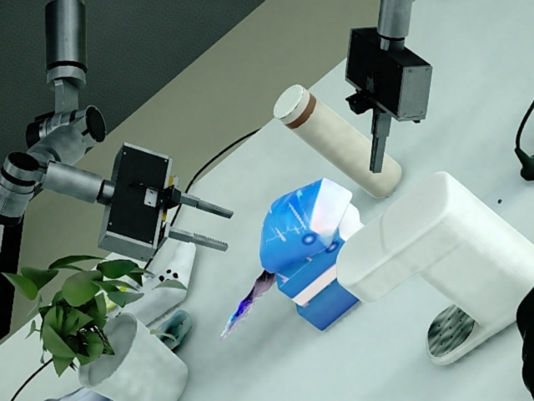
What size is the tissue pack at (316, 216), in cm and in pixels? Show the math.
Real span ~ 14.1 cm
Endpoints: (260, 242), (349, 202)
Span in pixels = sqrt((349 - 260)**2 + (242 - 202)**2) = 98 px
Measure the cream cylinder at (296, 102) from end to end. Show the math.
Real span ~ 6.1 cm
Endpoints: (281, 122), (307, 90)
Span in pixels = sqrt((307 - 281)**2 + (122 - 90)**2) = 41 px
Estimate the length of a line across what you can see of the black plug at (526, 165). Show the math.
Real span ~ 4.5 cm
Endpoints: (523, 151), (531, 181)
Span in pixels = sqrt((531 - 523)**2 + (181 - 151)**2) = 31 px
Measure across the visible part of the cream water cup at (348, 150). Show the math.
Real span ~ 6.3 cm
Endpoints: (335, 167), (362, 134)
Span in pixels = sqrt((362 - 335)**2 + (167 - 134)**2) = 43 px
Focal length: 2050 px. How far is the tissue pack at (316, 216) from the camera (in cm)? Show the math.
Depth = focal length * real span / span in pixels = 2050 * 14.1 / 98 = 294.9 cm
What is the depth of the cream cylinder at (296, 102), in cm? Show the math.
Depth = focal length * real span / span in pixels = 2050 * 6.1 / 41 = 305.0 cm
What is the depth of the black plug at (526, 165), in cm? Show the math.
Depth = focal length * real span / span in pixels = 2050 * 4.5 / 31 = 297.6 cm
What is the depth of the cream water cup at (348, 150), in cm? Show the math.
Depth = focal length * real span / span in pixels = 2050 * 6.3 / 43 = 300.3 cm
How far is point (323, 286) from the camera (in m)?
2.97
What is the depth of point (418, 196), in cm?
264.0
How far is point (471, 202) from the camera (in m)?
2.62
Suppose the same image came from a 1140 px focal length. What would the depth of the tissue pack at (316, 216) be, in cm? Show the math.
Depth = focal length * real span / span in pixels = 1140 * 14.1 / 98 = 164.0 cm
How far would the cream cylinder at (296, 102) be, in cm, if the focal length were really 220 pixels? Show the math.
Depth = focal length * real span / span in pixels = 220 * 6.1 / 41 = 32.7 cm
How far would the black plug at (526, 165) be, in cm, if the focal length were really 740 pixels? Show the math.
Depth = focal length * real span / span in pixels = 740 * 4.5 / 31 = 107.4 cm
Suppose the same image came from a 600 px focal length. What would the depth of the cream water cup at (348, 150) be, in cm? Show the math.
Depth = focal length * real span / span in pixels = 600 * 6.3 / 43 = 87.9 cm
